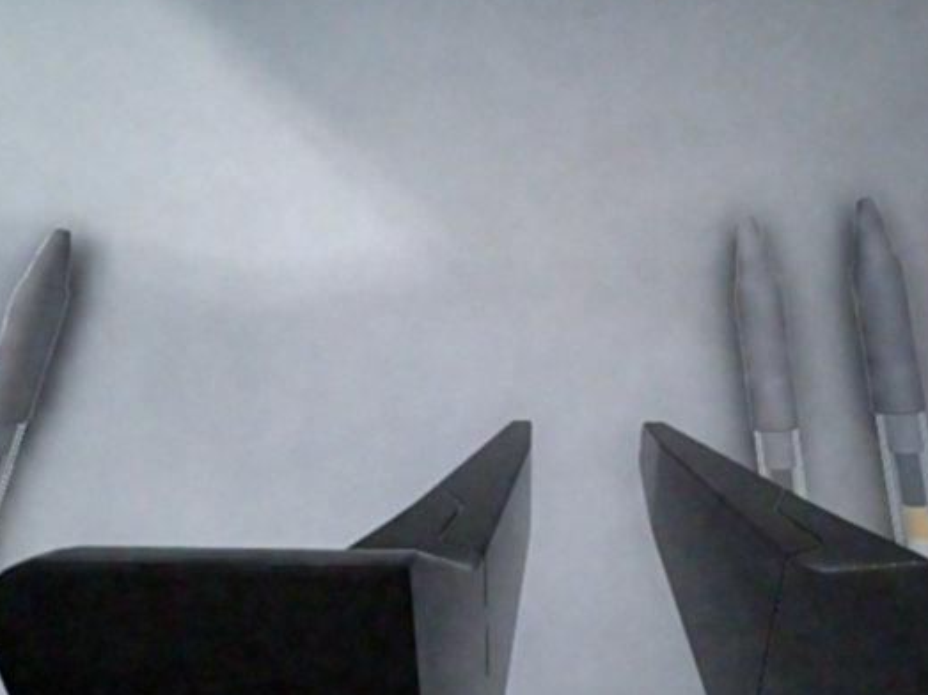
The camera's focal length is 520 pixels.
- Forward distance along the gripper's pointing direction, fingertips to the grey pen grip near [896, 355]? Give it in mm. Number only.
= 31
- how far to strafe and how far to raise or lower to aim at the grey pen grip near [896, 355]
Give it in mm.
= right: 82, up: 9
